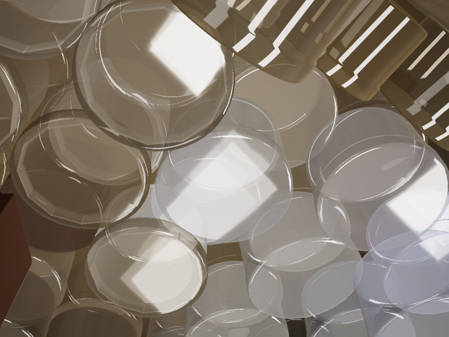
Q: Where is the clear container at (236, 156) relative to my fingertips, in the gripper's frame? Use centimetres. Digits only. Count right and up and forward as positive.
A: (+0.4, -10.6, +21.5)
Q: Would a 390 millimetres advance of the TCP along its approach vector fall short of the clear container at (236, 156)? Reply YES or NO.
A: NO
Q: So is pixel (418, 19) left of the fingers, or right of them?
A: right
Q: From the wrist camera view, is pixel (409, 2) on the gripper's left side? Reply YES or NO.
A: NO
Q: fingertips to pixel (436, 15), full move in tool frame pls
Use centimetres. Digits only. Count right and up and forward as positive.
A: (+12.4, -2.1, +23.6)
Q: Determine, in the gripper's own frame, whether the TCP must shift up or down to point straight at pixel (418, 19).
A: down
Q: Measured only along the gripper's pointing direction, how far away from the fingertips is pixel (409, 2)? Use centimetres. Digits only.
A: 34.9
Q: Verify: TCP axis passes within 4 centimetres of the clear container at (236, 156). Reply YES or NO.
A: NO
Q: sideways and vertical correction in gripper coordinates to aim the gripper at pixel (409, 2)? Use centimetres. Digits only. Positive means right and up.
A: (+14.7, -3.7)
